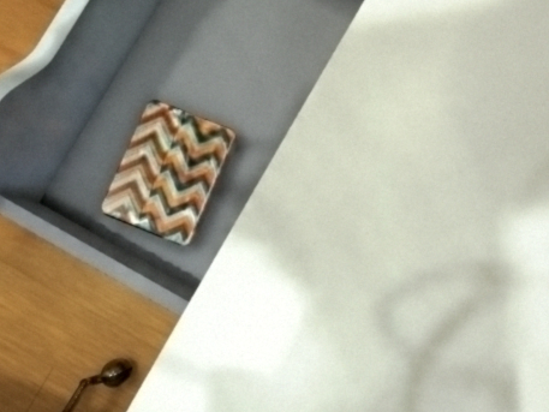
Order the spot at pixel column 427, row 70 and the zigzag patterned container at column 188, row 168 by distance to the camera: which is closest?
spot at pixel column 427, row 70
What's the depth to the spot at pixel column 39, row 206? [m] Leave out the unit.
0.394
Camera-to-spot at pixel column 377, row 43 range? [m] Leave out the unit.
0.251
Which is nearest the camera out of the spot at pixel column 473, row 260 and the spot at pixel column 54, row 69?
spot at pixel column 473, row 260
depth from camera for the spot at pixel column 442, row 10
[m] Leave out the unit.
0.250
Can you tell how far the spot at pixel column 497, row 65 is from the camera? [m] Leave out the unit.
0.242
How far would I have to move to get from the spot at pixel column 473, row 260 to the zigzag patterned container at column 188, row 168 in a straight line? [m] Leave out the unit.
0.242
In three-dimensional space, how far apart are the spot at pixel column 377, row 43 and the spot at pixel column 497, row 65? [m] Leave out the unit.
0.066
